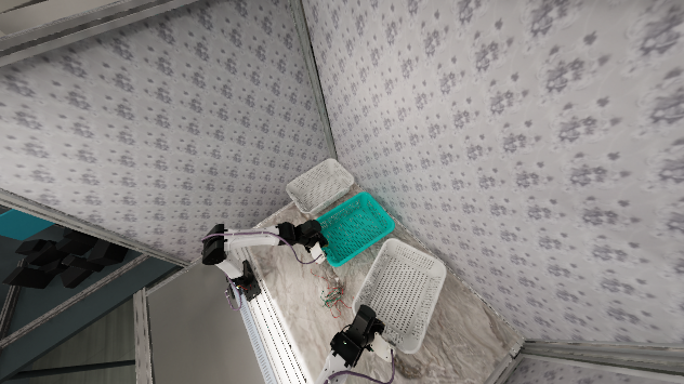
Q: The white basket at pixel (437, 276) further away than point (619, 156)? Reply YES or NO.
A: YES
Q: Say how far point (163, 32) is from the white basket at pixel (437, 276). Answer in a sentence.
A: They're about 48.0 inches apart.
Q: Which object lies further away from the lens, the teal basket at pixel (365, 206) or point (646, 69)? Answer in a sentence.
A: The teal basket at pixel (365, 206) is more distant.
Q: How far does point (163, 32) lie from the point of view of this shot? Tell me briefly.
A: Close to 22.1 inches.
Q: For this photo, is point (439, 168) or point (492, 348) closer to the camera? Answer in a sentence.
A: Point (439, 168) is nearer.
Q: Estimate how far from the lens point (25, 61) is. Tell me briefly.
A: Maybe 18.2 inches.
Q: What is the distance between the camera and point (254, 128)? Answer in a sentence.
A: It's 34.6 inches away.
